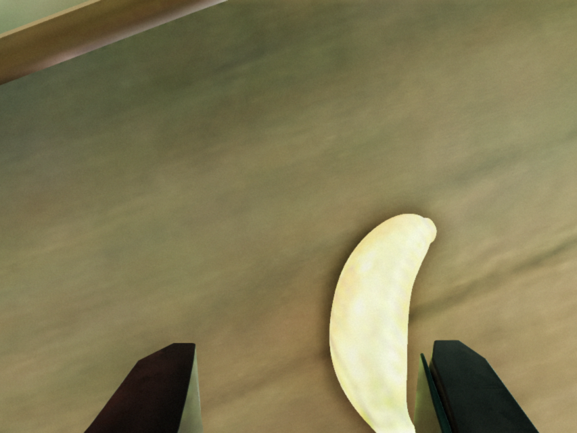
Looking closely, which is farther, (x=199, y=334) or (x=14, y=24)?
(x=199, y=334)

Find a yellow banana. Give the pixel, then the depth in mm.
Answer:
(381,400), 191 mm

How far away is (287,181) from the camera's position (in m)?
0.208

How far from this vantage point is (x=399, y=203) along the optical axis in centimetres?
20.8

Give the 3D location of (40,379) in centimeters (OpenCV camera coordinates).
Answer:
(-8.1, 5.3, 21.1)

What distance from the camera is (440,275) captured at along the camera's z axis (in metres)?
0.209

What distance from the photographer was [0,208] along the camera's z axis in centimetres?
20.9

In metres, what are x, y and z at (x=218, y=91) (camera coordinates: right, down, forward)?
(-0.023, -0.040, 0.208)

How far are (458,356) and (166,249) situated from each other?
108mm

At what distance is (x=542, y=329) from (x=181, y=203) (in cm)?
12.5

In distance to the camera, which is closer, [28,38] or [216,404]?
[28,38]

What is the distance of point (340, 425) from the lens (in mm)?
210

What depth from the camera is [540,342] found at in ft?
0.685

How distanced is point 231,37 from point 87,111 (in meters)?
0.052

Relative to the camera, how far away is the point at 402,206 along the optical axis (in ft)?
0.683

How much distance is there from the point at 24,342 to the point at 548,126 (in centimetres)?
18.5

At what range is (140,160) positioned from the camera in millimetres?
208
